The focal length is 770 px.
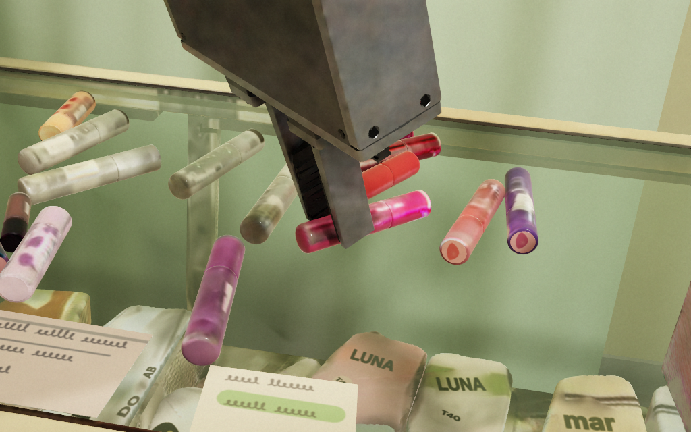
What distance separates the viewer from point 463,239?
1.361ft

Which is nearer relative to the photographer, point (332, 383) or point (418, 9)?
point (418, 9)

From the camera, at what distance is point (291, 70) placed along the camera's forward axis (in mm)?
313

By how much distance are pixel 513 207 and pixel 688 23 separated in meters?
1.062

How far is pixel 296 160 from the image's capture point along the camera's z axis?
16.13 inches

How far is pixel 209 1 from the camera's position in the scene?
0.347m

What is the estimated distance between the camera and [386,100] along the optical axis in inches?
11.75

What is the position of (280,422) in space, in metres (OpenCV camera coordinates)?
(-0.026, 0.082, 0.307)

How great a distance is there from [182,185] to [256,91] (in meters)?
0.122

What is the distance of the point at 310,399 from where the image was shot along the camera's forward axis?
1.047 ft

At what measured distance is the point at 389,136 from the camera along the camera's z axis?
0.307m

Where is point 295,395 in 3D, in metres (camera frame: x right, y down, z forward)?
(-0.021, 0.074, 0.321)

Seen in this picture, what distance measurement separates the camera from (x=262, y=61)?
13.12 inches

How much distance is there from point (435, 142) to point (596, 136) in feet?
0.491

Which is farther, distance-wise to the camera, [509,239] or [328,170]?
[509,239]

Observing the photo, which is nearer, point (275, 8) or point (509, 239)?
point (275, 8)

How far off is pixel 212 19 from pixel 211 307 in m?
0.132
